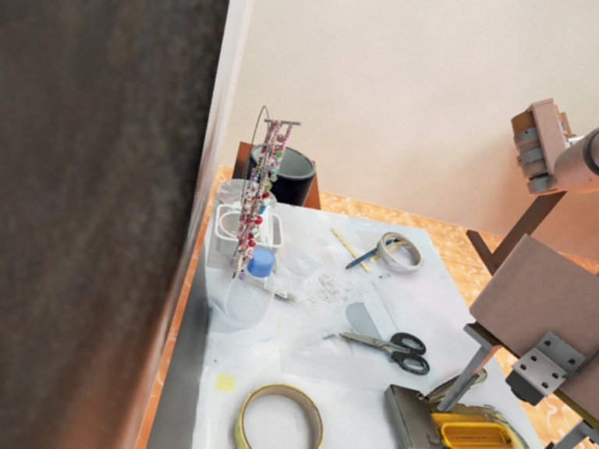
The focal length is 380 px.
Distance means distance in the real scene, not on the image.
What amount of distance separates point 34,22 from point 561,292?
35.1 cm

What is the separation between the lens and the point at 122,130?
0.267m

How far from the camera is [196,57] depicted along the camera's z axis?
512 mm

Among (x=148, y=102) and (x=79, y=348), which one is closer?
(x=79, y=348)

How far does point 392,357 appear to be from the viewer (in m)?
0.493

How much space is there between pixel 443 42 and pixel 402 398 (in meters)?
1.904

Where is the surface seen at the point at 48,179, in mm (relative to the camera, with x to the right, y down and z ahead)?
(-115, -21, 176)

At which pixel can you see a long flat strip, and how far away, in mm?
[309,367], 448 mm

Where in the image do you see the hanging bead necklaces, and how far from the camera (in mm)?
(246, 235), 342 mm

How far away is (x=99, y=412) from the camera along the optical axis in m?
0.422

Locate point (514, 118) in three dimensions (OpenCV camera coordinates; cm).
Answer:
(32.5, -16.0, 58.0)

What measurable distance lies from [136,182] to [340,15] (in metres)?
1.764

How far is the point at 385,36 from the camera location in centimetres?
185.5

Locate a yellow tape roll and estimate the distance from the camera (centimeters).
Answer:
(283, 389), 40.4 centimeters

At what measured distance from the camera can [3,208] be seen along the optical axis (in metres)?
0.146

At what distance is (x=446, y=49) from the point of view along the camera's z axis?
6.227ft

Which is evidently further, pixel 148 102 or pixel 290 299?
pixel 290 299

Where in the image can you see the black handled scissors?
[405, 352]

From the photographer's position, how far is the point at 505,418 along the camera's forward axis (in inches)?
18.22

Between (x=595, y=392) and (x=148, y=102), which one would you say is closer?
(x=595, y=392)

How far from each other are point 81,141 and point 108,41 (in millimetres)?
56
